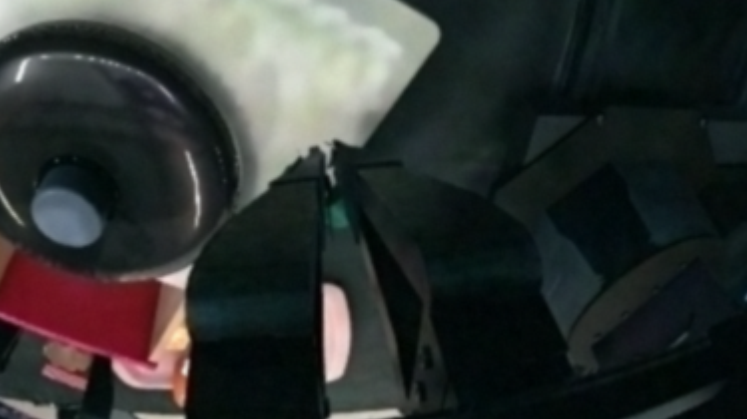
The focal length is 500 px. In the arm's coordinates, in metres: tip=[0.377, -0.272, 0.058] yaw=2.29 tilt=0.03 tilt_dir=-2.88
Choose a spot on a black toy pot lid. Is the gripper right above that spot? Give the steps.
Black toy pot lid: at (56, 162)
Going straight down, the gripper lands at: (317, 104)
Offset right in the picture ≈ -0.088 m
Offset up in the picture ≈ 0.000 m
Picture right, in the arm's axes = (cos(yaw), sin(yaw)) = (cos(2.29), sin(2.29)) = (-0.659, 0.752)
Picture up, in the arm's axes = (-sin(yaw), cos(yaw)) = (-0.752, -0.659)
Move = offset right × picture right + offset up × picture up = -0.088 × (-0.659, 0.752) + 0.000 × (-0.752, -0.659) = (0.058, -0.066) m
New position = tip + move = (0.377, -0.272) + (0.058, -0.066) = (0.435, -0.338) m
Distance to move = √(0.058² + (-0.066)²) = 0.088 m
Lined up (within 0.02 m)? 0.088 ≥ 0.02, so no
